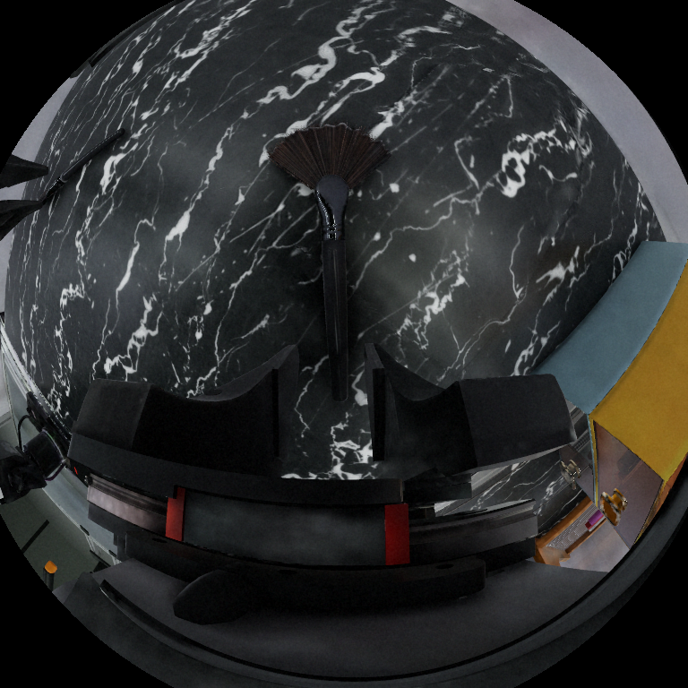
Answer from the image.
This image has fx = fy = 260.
> The black makeup brush at (331, 160) from pixel (376, 149), distance?
3.2 centimeters.
> Of the black makeup brush at (331, 160) and pixel (539, 348), which lies nearer to the camera?
The black makeup brush at (331, 160).
> Length of the straight line joining pixel (435, 345) and pixel (380, 53)?
24.2 centimeters.
> What's the range from the camera to pixel (376, 149)?
13.9 centimeters.
